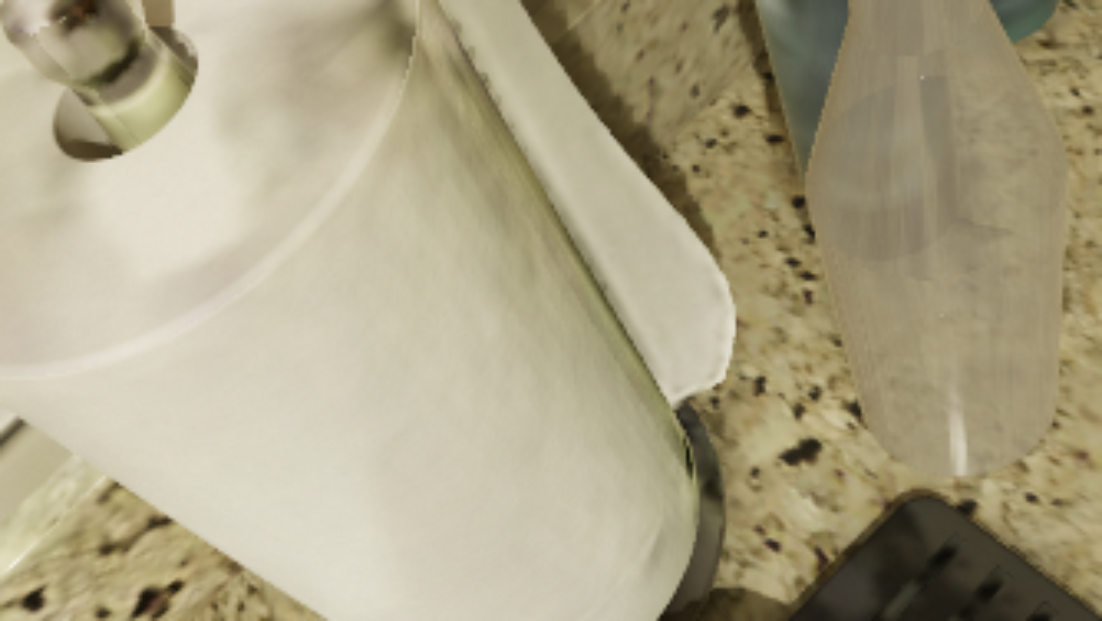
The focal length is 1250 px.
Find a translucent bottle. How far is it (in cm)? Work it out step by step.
Position in the image: (905, 143)
Edges: (814, 133), (1058, 133)
Size in pixels = 1058 - 814 = 244 px
Physical size ≈ 6.8 cm
Distance = focal length * physical size / size in pixels = 1250 * 6.8 / 244 = 34.8 cm
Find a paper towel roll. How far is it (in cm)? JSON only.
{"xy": [351, 196], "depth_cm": 27.0}
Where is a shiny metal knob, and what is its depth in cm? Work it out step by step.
Position in the image: (77, 44)
Edges: (59, 83), (141, 1)
Size in pixels = sqrt((141 - 59)^2 + (83 - 1)^2) = 116 px
Physical size ≈ 2.7 cm
Distance = focal length * physical size / size in pixels = 1250 * 2.7 / 116 = 29.1 cm
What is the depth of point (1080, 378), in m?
0.490
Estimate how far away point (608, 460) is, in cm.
41.1
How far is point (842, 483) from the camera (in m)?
0.503
